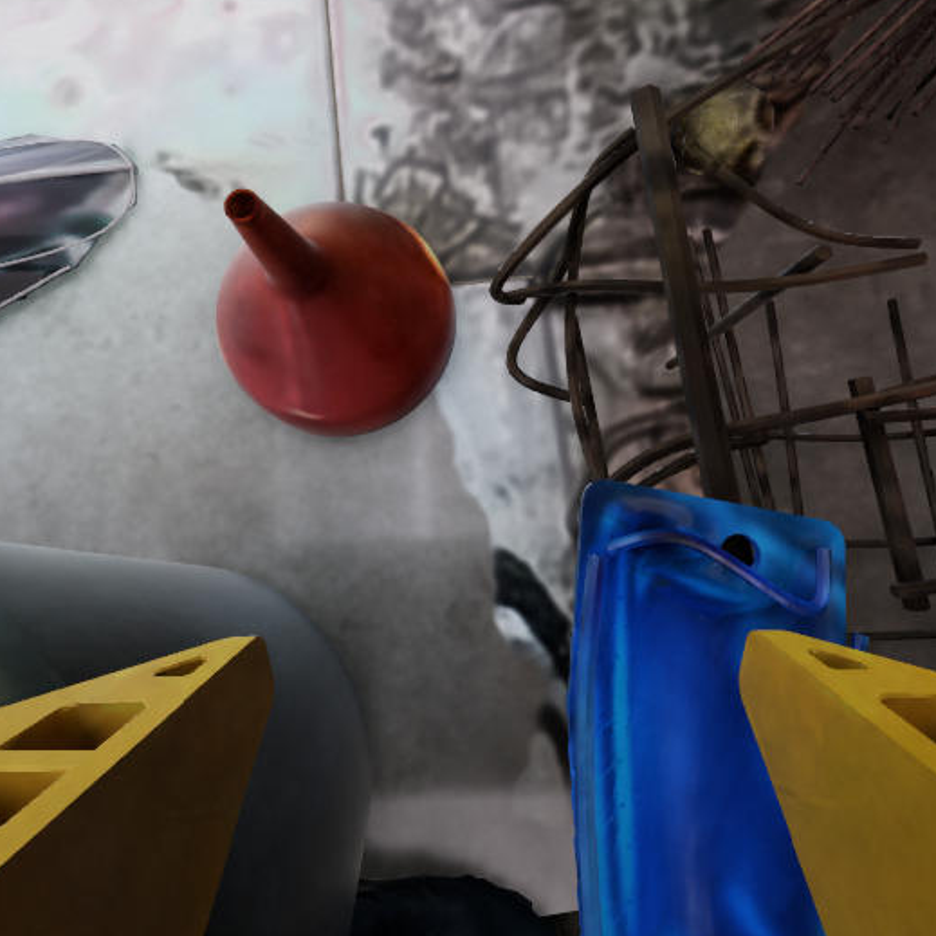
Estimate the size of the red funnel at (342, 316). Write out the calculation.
Real size: about 14.4 cm
Edges: (216, 307), (456, 325)
Size in pixels = sqrt((456 - 216)^2 + (325 - 307)^2) = 241 px
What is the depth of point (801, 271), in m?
0.197
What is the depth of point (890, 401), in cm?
17.9
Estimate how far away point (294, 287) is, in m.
0.275
